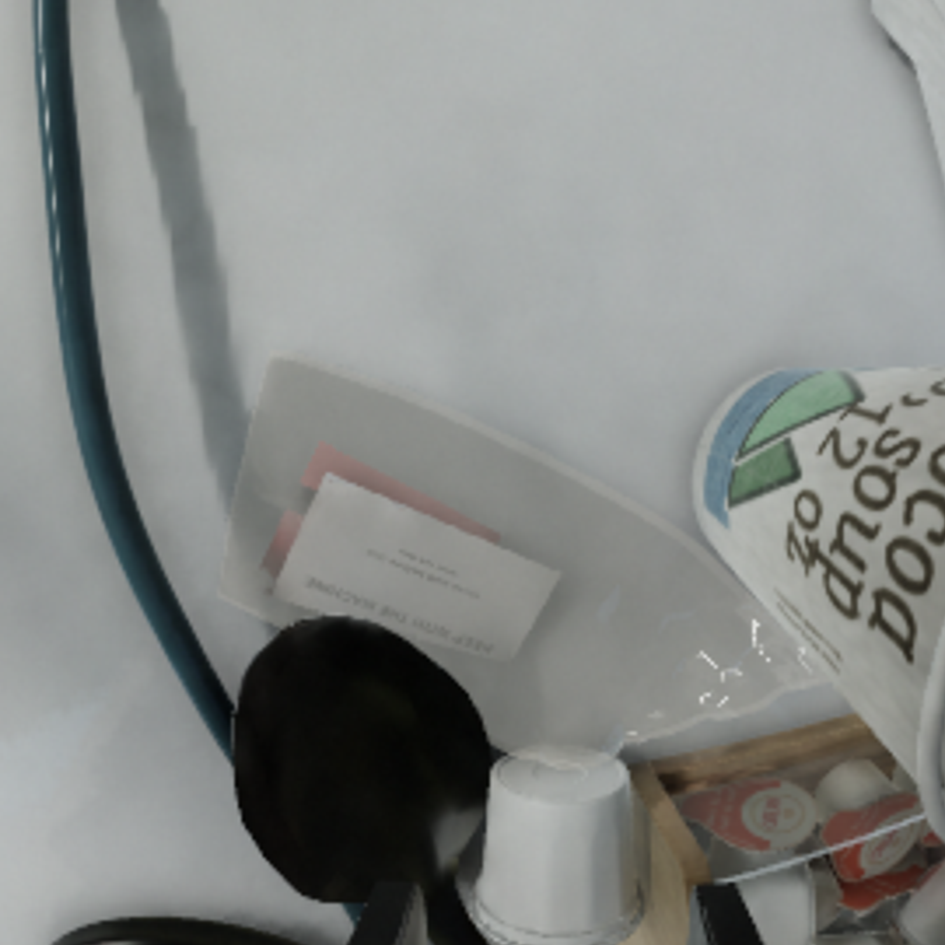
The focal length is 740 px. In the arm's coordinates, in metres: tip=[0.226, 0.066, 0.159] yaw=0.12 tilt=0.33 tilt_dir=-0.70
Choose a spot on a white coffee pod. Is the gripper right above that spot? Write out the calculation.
White coffee pod: at (554, 869)
Going straight down, the gripper lands at: (477, 674)
Error right in the picture ≈ 0.013 m
Error up in the picture ≈ -0.043 m
Picture right, in the arm's axes = (cos(yaw), sin(yaw)) = (cos(0.12), sin(0.12)) = (0.993, 0.120)
Picture up, in the arm's axes = (-sin(yaw), cos(yaw)) = (-0.120, 0.993)
Move = error right × picture right + error up × picture up = 0.013 × (0.993, 0.120) + (-0.043) × (-0.120, 0.993) = (0.018, -0.041) m
Goal = tip + move = (0.226, 0.066) + (0.018, -0.041) = (0.244, 0.025) m
Distance to move = √(0.018² + (-0.041)²) = 0.045 m
Lined up (within 0.02 m)? 0.045 ≥ 0.02, so no
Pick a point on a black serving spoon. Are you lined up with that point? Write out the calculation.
Black serving spoon: at (320, 715)
Going straight down, the gripper lands at: (477, 674)
Error right in the picture ≈ -0.041 m
Error up in the picture ≈ -0.008 m
Picture right, in the arm's axes = (cos(yaw), sin(yaw)) = (cos(0.12), sin(0.12)) = (0.993, 0.120)
Picture up, in the arm's axes = (-sin(yaw), cos(yaw)) = (-0.120, 0.993)
Move = error right × picture right + error up × picture up = -0.041 × (0.993, 0.120) + (-0.008) × (-0.120, 0.993) = (-0.040, -0.013) m
Goal = tip + move = (0.226, 0.066) + (-0.040, -0.013) = (0.186, 0.053) m
Distance to move = √((-0.040)² + (-0.013)²) = 0.042 m
Lined up (within 0.02 m)? 0.042 ≥ 0.02, so no
